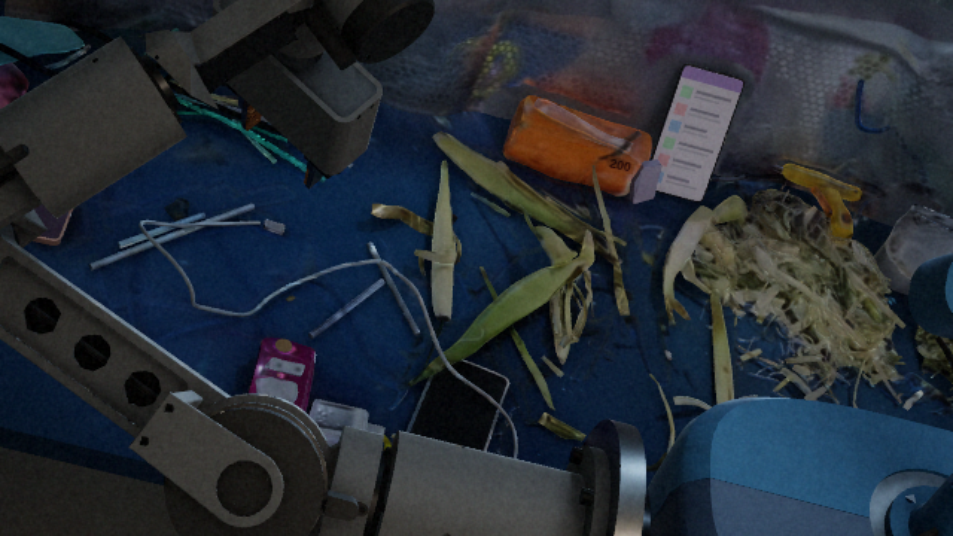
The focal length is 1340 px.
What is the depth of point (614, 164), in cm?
160.3
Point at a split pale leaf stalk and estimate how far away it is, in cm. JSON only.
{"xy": [559, 314], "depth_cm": 146.7}
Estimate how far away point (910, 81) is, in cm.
156.1
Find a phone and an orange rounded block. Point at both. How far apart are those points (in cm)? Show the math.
Phone: pixel (700, 128), depth ≈ 163.2 cm
Orange rounded block: pixel (547, 134), depth ≈ 158.7 cm
Gap across the image ≈ 19.0 cm
Depth gap = 163.2 - 158.7 = 4.5 cm
Distance = √(gap across the image² + depth gap²) = √(19.0² + 4.5²) = 19.5 cm
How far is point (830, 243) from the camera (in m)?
1.610
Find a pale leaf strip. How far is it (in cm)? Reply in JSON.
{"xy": [719, 338], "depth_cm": 150.4}
